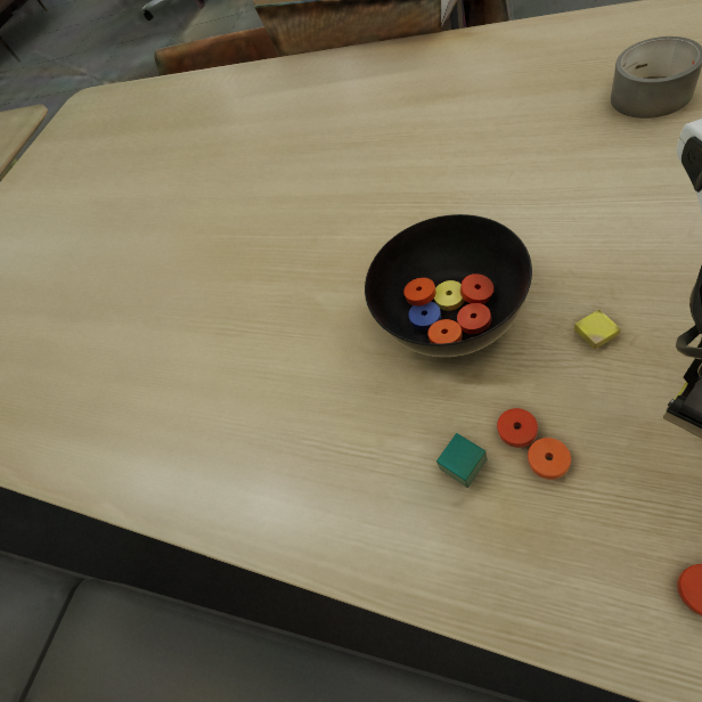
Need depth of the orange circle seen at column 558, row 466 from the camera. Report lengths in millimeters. 436
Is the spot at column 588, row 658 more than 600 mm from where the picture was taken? No.
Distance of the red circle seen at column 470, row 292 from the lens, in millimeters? 543
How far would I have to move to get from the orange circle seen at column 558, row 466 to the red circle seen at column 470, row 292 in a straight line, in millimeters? 205
